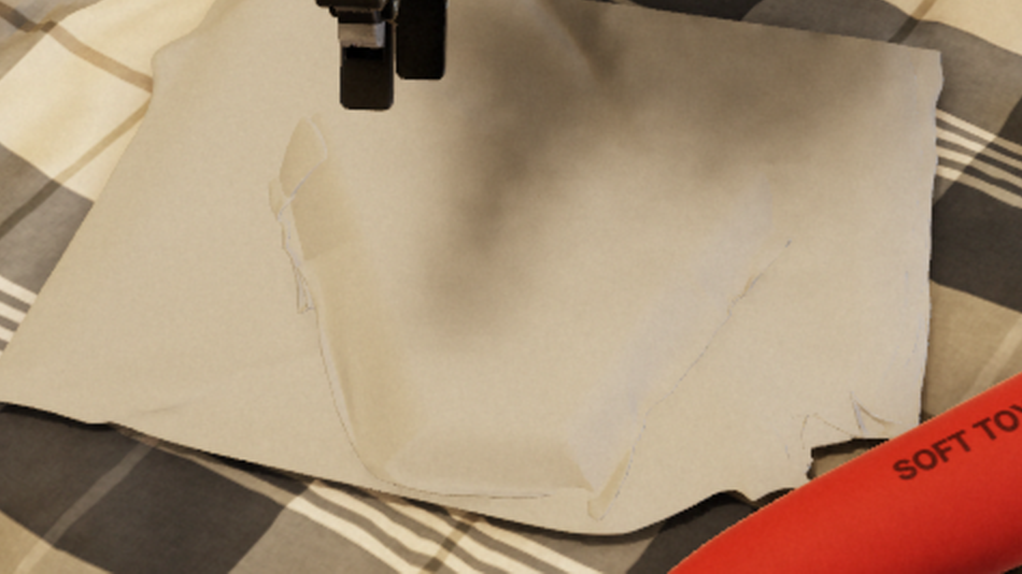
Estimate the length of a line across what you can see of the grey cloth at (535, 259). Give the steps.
True span ~ 41.3 cm
Endpoints: (97, 198), (929, 315)
Span in pixels = sqrt((929 - 97)**2 + (315 - 198)**2) = 840 px
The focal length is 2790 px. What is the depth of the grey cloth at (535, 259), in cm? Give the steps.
Distance = focal length * true span / span in pixels = 2790 * 41.3 / 840 = 137.2 cm
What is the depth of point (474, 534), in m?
1.200
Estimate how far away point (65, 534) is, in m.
1.225
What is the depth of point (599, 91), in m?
1.381
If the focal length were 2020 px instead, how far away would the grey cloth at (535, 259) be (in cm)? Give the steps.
Distance = focal length * true span / span in pixels = 2020 * 41.3 / 840 = 99.3 cm
